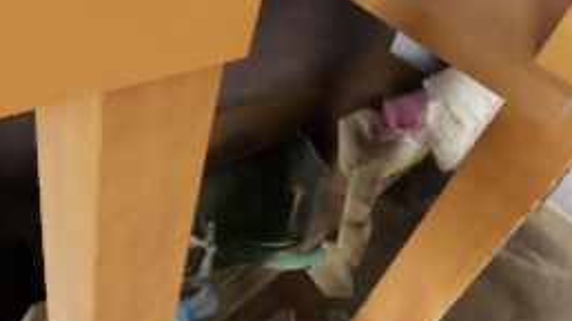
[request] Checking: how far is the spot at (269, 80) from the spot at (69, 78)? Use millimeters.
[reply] 1091 millimeters
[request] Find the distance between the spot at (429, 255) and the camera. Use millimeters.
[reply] 391 millimeters
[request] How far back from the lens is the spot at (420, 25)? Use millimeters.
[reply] 322 millimeters
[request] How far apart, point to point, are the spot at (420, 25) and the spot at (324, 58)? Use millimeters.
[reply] 987 millimeters
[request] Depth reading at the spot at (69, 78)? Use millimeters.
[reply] 112 millimeters
